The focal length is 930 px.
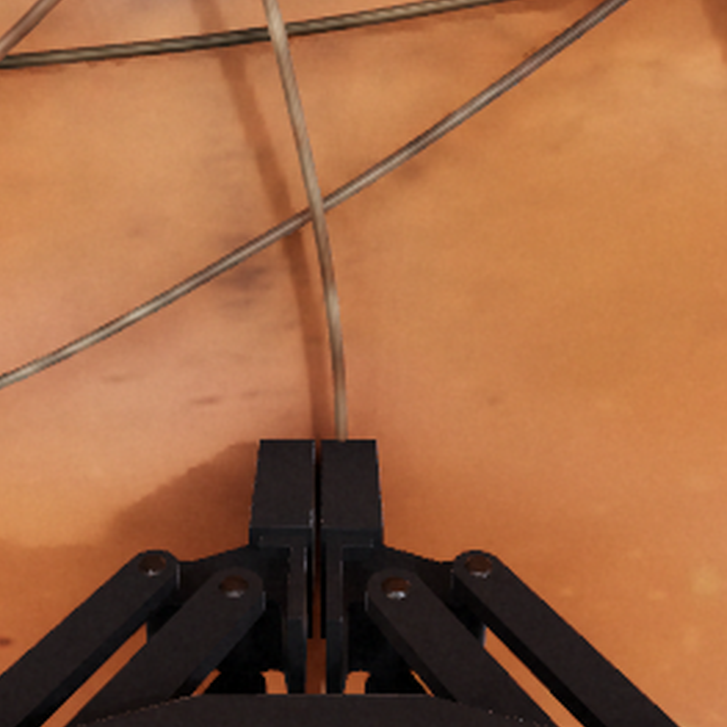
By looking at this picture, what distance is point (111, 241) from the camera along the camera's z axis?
0.125 metres

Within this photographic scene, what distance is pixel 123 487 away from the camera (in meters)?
0.142

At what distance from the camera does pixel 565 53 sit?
116 mm

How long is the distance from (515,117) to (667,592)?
0.080m

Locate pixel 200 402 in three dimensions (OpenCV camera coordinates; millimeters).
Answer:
(-24, 5, 136)

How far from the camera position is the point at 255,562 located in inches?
4.64

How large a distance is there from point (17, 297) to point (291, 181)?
0.042 meters

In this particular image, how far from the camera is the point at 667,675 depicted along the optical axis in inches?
6.30

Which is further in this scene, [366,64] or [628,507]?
[628,507]

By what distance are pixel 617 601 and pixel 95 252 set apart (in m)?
0.097

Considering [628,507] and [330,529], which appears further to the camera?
[628,507]

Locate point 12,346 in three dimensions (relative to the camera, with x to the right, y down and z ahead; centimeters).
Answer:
(-5.0, -0.3, 13.2)

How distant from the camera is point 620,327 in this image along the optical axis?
5.24 inches

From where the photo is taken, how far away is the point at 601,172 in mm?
123

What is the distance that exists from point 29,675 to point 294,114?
69mm

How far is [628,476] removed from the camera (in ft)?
0.471

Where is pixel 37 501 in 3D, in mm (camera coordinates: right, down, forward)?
(-50, 21, 143)

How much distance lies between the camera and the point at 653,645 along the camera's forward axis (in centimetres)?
15.7

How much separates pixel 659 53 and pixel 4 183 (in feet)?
0.288
